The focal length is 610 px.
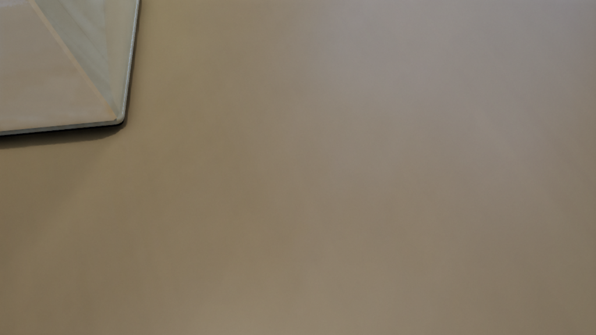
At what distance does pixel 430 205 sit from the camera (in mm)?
185

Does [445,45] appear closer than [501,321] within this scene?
No

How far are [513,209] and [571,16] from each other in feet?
0.320

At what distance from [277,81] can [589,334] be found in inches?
5.06

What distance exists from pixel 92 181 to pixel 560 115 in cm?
15.6

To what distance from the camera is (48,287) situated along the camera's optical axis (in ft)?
0.573

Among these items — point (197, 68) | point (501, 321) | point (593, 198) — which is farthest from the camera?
point (197, 68)

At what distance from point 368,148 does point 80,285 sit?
0.098 m

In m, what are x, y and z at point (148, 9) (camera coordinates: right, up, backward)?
(-0.062, 0.066, -0.252)

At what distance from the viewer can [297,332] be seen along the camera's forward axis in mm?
162

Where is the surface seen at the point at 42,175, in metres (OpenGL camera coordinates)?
(-0.084, -0.003, -0.200)

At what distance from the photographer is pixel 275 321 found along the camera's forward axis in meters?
0.165

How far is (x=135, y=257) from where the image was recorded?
17.9 centimetres

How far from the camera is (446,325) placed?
0.530 ft

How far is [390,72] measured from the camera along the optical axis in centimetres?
22.2

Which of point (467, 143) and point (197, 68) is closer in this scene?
point (467, 143)

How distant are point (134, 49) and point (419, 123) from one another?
11.3 centimetres

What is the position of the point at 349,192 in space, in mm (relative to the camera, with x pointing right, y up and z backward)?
(16, -8, -190)

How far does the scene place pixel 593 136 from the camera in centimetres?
19.8

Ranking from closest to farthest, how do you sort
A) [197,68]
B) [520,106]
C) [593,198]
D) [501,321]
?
[501,321]
[593,198]
[520,106]
[197,68]

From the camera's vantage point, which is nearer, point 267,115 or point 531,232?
point 531,232

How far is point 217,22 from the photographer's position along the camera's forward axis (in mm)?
245

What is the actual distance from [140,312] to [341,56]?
11.8 centimetres
